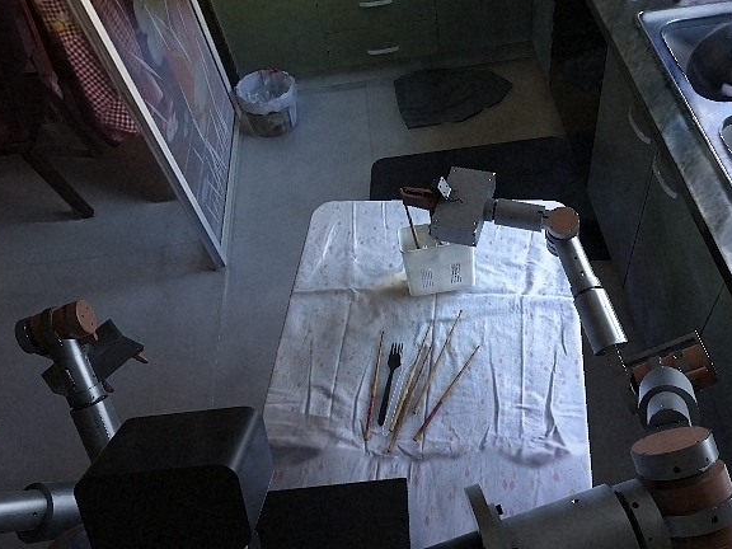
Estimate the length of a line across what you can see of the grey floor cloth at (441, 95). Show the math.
Actual span ~ 52.9 cm
Opposite edges: (397, 102), (513, 85)
Span in pixels = sqrt((513 - 397)**2 + (102 - 85)**2) = 117 px
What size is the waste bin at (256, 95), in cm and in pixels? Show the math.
Actual span ~ 31.0 cm
Opposite edges: (265, 70), (265, 138)
Span in pixels = 138 - 70 = 68 px
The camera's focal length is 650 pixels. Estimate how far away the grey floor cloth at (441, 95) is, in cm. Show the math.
Distance from the camera = focal length * actual span / span in pixels = 650 * 52.9 / 117 = 293.9 cm
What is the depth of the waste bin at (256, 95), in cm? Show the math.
Distance from the camera = focal length * actual span / span in pixels = 650 * 31.0 / 68 = 296.3 cm
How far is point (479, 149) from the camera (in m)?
2.735
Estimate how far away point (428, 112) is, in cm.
289.8
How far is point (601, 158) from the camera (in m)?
2.117
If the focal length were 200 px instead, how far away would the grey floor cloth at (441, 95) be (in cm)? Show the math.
Distance from the camera = focal length * actual span / span in pixels = 200 * 52.9 / 117 = 90.4 cm
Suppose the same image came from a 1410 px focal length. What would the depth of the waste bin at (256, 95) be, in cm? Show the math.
Distance from the camera = focal length * actual span / span in pixels = 1410 * 31.0 / 68 = 642.8 cm
